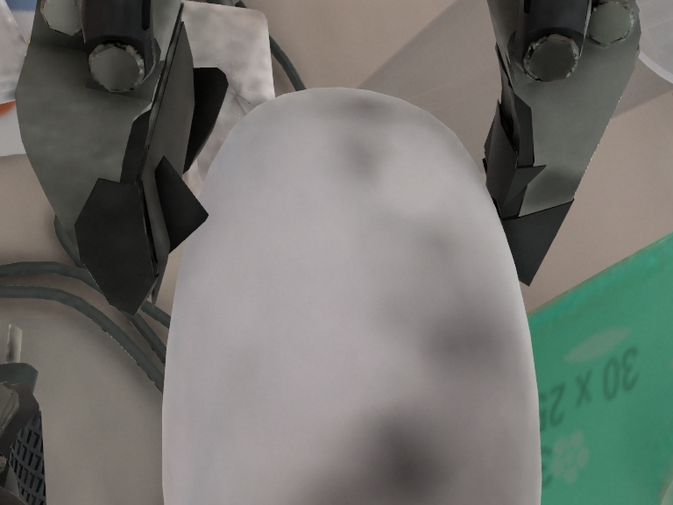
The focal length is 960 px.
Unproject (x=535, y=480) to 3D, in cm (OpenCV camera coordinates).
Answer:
(2.9, 3.3, 14.0)

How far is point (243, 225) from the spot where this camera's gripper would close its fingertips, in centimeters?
3.3

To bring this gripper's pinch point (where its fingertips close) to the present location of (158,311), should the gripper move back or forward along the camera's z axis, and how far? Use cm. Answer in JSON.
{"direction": "forward", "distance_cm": 22.8}

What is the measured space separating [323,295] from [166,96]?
0.048m

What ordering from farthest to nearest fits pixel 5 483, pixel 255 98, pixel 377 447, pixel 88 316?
pixel 255 98, pixel 88 316, pixel 377 447, pixel 5 483

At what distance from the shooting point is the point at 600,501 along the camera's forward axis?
1.242ft

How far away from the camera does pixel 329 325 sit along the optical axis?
0.455 ft

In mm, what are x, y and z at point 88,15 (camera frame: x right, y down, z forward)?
(-34, -32, 130)

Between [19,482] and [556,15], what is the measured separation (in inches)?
3.70

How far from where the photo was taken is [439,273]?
5.73 inches

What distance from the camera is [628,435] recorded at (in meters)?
0.375

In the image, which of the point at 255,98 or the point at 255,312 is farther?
the point at 255,98

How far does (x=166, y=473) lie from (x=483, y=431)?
4.8 centimetres

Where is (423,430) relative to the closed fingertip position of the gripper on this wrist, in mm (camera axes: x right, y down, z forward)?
(9, 0, -15)

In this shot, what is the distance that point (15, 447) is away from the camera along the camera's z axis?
0.111 metres

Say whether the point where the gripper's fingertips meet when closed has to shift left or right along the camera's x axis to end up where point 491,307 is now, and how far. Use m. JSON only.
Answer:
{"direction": "right", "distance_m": 0.021}

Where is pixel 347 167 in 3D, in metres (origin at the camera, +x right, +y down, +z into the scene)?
(0.002, -0.014, 0.158)

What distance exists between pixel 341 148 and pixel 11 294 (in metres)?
0.215

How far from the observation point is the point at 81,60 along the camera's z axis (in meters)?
0.146

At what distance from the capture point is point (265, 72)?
0.431 meters

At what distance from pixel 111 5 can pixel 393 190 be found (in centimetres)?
5.3

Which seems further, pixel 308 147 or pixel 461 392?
pixel 308 147

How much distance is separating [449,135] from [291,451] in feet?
0.224

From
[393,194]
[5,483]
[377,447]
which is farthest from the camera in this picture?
[393,194]

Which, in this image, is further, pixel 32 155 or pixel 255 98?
pixel 255 98

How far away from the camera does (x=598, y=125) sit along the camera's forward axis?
0.156 metres

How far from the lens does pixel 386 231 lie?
0.149m
